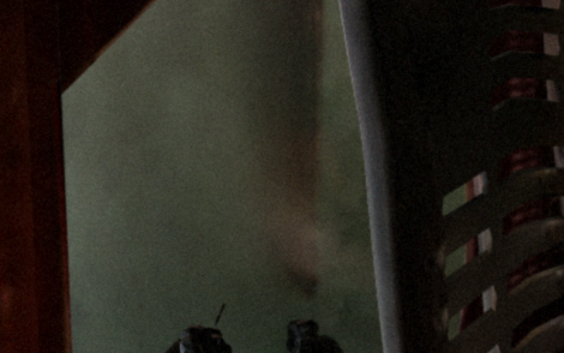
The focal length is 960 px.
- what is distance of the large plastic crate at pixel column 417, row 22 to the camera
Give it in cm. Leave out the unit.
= 23.8
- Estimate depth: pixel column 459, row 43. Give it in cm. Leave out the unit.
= 25.9
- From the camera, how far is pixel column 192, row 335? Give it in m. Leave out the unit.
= 0.086
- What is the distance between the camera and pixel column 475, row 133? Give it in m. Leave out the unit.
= 0.268
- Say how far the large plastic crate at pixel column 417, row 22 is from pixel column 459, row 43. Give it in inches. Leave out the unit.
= 1.0
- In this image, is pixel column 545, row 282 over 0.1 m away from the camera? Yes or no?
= yes
